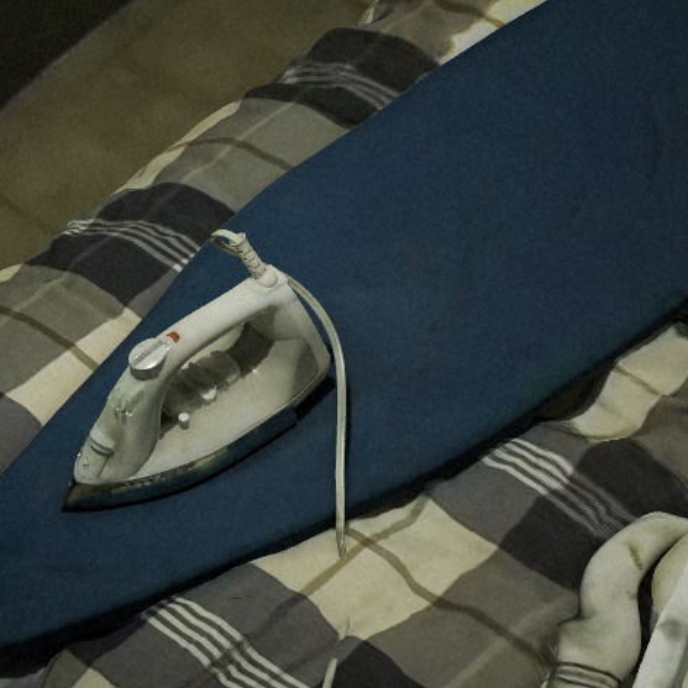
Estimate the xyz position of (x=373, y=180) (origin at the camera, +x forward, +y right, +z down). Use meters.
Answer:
(2.155, 0.027, -0.151)

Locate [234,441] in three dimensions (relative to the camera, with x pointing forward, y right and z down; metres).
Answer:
(1.927, -0.090, 0.081)

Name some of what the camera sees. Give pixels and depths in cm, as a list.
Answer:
- white sock (595,637): 182.8 cm
- iron cable (341,443): 193.7 cm

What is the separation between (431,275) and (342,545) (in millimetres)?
293

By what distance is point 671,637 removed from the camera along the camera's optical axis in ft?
5.220

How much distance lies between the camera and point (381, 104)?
89.05 inches

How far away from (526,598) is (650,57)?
0.626m

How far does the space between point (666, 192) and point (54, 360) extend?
57.7 cm

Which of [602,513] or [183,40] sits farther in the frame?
[183,40]

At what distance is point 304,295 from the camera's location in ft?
6.494

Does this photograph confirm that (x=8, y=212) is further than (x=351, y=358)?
Yes

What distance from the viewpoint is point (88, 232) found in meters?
2.214

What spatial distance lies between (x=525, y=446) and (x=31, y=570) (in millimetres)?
428

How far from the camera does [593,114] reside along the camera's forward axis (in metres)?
2.207

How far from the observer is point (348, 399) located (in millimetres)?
1991

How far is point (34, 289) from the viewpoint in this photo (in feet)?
6.951

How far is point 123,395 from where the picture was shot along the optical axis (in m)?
1.867
